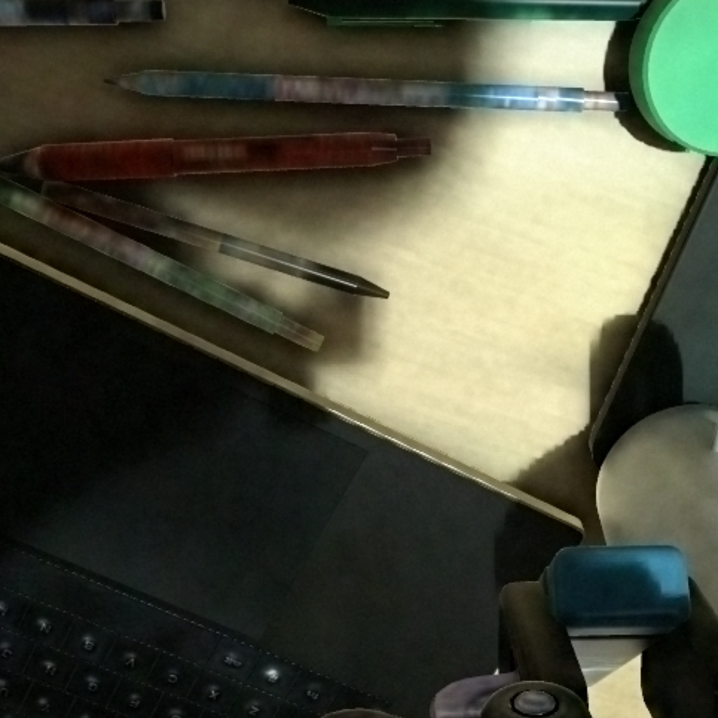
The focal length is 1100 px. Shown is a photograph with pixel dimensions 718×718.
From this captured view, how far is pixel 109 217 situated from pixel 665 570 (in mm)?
303

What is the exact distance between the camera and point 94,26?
390 mm

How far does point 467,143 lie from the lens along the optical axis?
0.404 metres

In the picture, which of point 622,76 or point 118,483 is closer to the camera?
point 622,76

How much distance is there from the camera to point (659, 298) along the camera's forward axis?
41.3cm

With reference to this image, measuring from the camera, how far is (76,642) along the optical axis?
0.457 metres

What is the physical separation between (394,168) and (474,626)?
0.193 meters

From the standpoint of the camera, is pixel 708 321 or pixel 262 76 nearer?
pixel 262 76

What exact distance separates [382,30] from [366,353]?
120mm

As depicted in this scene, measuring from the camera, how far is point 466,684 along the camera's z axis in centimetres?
13.8

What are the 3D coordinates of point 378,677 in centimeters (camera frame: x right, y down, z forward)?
(0.8, 13.6, 46.6)

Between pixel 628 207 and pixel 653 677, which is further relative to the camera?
pixel 628 207

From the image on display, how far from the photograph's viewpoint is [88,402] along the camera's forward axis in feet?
1.382

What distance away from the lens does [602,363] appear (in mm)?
435

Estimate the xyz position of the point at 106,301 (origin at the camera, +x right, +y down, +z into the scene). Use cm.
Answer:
(-9.3, -2.1, 41.1)

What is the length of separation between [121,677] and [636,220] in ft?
0.925

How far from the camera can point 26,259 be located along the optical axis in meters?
0.409
